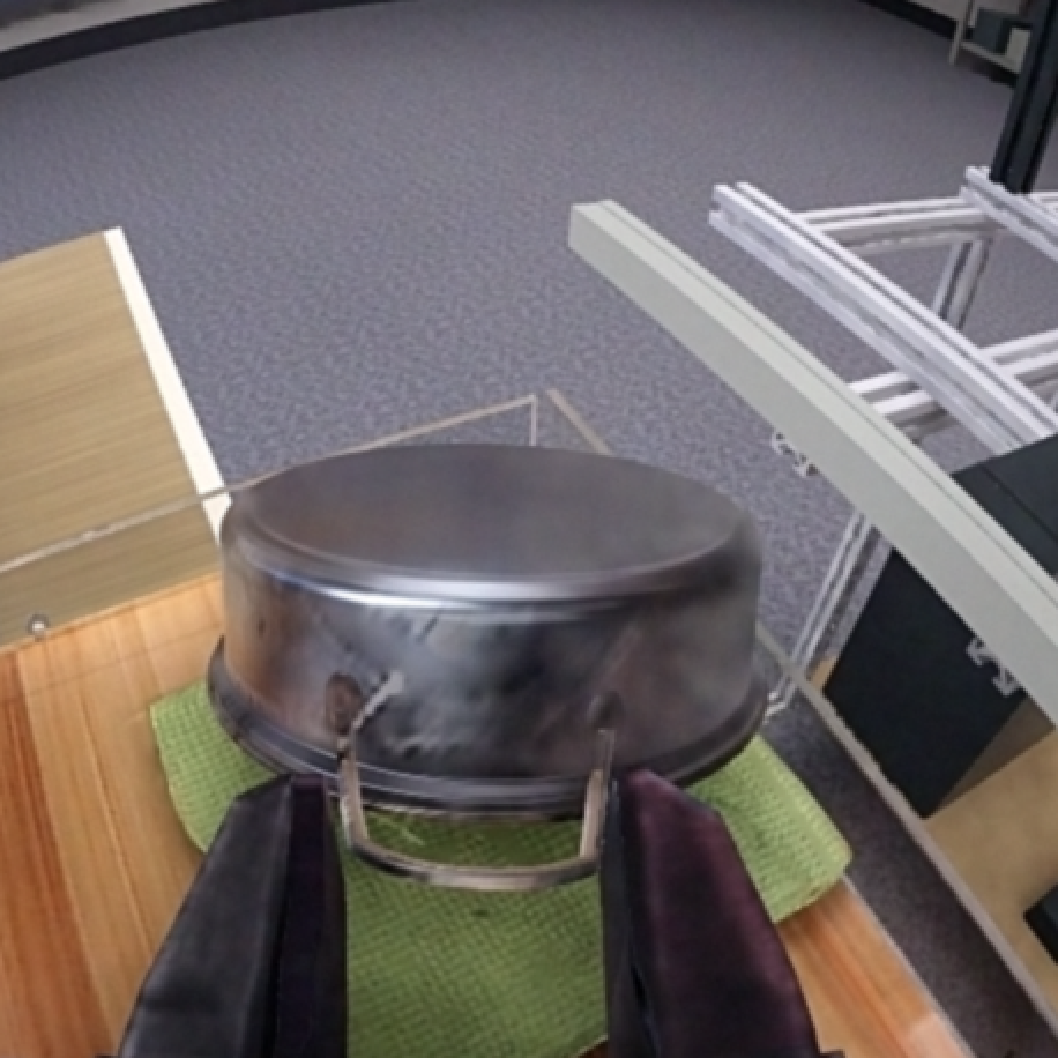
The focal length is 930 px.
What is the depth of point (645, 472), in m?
0.167
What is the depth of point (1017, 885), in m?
0.691
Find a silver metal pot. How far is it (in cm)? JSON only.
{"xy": [608, 594], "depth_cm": 11.3}
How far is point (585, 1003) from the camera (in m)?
0.144
